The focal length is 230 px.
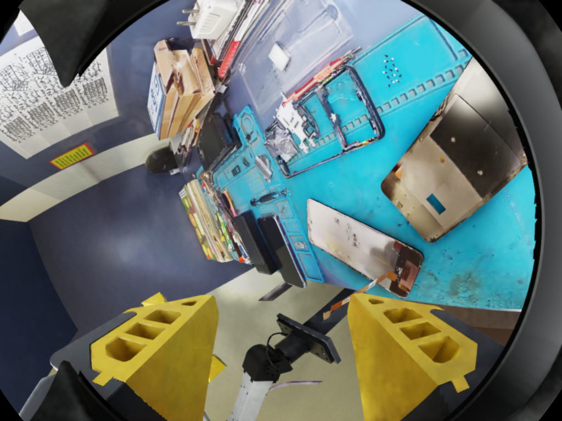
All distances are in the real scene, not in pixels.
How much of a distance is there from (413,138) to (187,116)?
0.346m

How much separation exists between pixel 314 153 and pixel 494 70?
243 millimetres

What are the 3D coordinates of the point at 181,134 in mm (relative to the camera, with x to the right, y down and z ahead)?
(-219, -168, 456)

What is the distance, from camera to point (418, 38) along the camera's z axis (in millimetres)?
106

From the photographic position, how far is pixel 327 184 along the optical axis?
0.248 m

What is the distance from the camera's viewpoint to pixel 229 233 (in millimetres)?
612

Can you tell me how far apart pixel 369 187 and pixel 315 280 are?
20.2cm

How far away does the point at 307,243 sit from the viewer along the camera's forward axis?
0.329 metres

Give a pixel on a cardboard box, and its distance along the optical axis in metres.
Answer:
(164,72), 0.245 metres

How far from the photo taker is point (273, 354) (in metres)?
0.427

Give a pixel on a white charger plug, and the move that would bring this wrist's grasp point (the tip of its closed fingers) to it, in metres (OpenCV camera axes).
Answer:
(201, 21), offset (-0.093, -0.262, 0.100)

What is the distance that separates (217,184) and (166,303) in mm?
482

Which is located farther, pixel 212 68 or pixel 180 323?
pixel 212 68

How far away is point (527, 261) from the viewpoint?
0.317ft

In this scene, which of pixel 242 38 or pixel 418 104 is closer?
pixel 418 104

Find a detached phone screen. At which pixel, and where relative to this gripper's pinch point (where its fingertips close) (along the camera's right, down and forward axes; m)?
[370, 251], offset (0.096, 0.004, 0.140)

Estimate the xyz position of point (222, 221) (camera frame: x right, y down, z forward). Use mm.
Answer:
(-161, 30, 619)

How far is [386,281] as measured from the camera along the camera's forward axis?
22.8cm

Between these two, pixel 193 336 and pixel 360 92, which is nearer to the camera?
pixel 193 336

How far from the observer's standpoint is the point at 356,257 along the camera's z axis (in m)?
0.254
